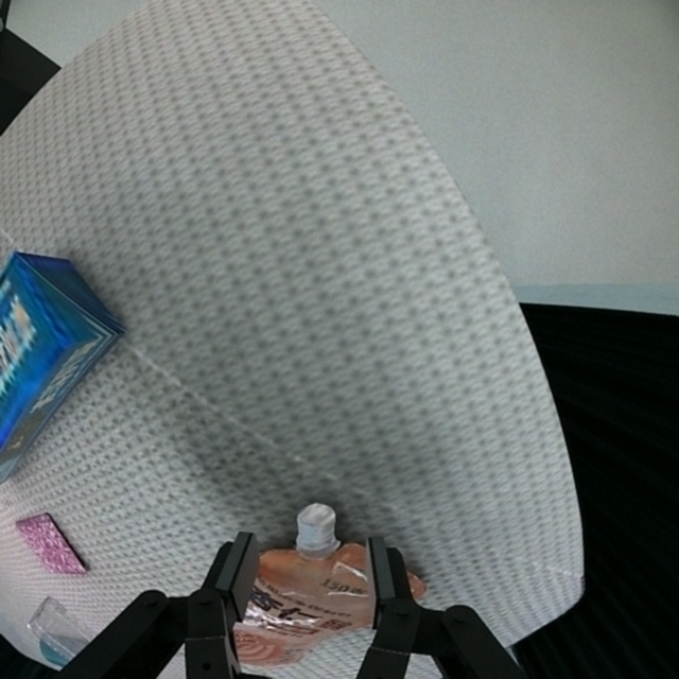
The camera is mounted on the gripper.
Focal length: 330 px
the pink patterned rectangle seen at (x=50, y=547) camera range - 17.0 cm
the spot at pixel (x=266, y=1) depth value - 12.3 cm
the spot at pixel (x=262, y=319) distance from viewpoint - 14.9 cm
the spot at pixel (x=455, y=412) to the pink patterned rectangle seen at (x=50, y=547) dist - 34.8 cm
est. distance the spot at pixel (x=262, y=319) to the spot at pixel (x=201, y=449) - 7.7 cm
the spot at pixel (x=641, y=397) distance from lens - 31.3 cm
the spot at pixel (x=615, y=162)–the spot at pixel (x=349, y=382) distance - 136.0 cm
